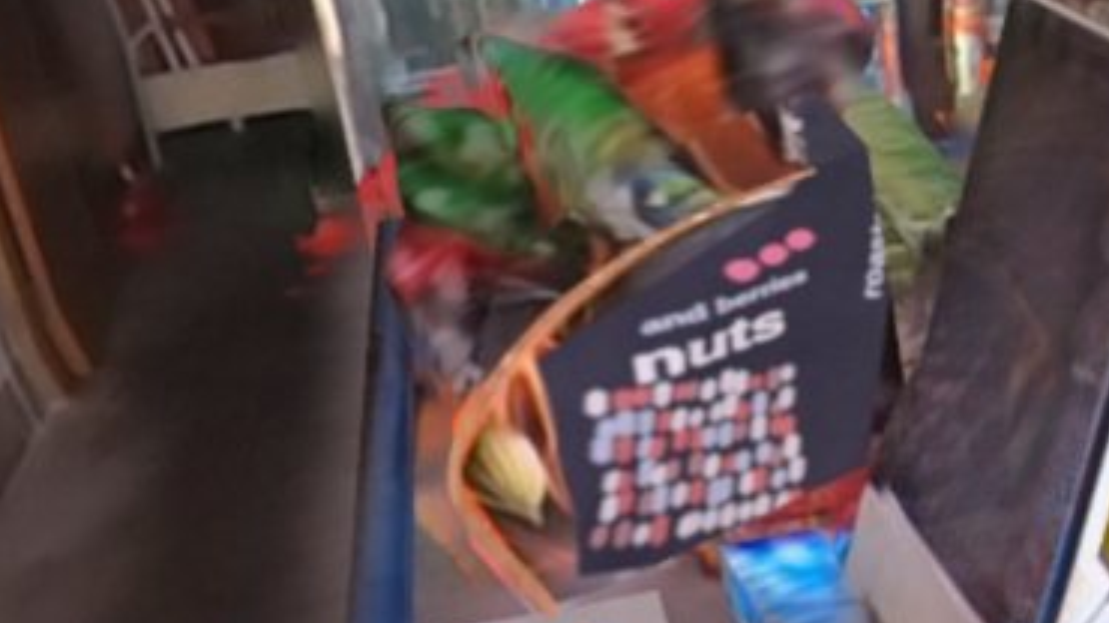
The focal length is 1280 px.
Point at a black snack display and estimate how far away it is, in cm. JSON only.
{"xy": [702, 318], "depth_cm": 75.9}
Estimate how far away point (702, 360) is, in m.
0.758
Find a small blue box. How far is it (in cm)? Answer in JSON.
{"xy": [777, 606], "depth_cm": 66.6}
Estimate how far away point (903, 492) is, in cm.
62.8
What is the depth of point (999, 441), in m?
0.543
